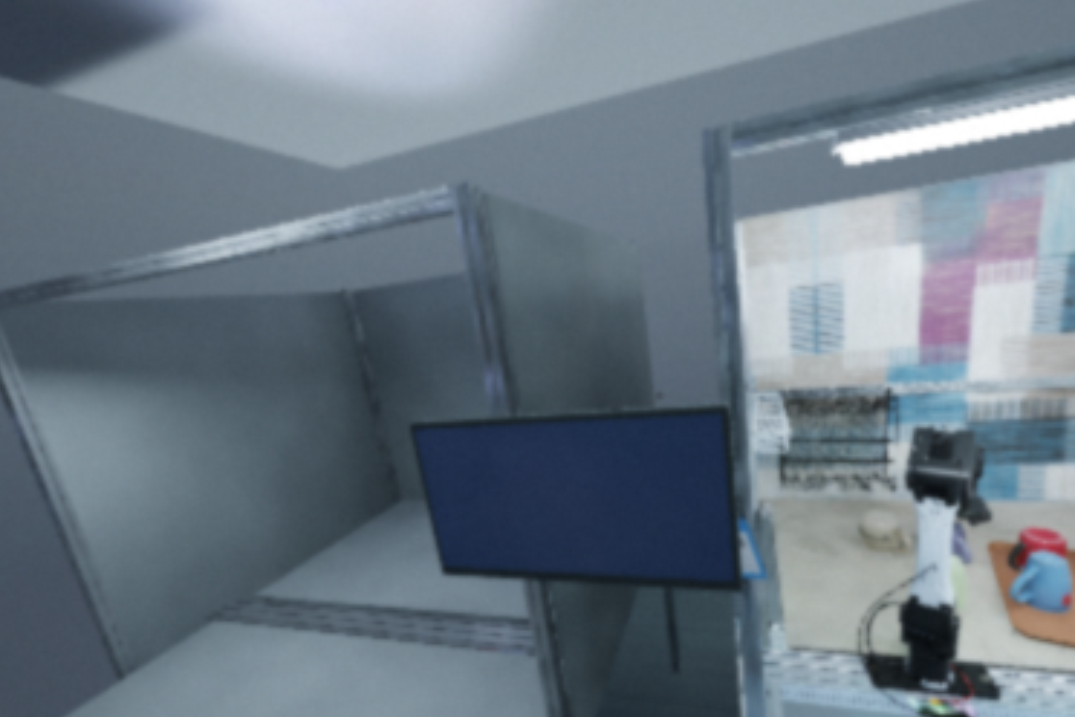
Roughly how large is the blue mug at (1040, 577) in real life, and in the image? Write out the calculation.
Actual size ~ 12.0 cm
Opposite edges: (1040, 552), (1040, 610)
Apparent size = 610 - 552 = 58 px
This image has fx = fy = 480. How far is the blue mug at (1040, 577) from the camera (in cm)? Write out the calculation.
Depth = focal length * actual size / apparent size = 480 * 12.0 / 58 = 99.3 cm
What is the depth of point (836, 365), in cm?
152.8
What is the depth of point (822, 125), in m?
0.511
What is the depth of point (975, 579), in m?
1.126
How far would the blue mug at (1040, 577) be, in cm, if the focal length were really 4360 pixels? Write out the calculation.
Depth = focal length * actual size / apparent size = 4360 * 12.0 / 58 = 902.1 cm
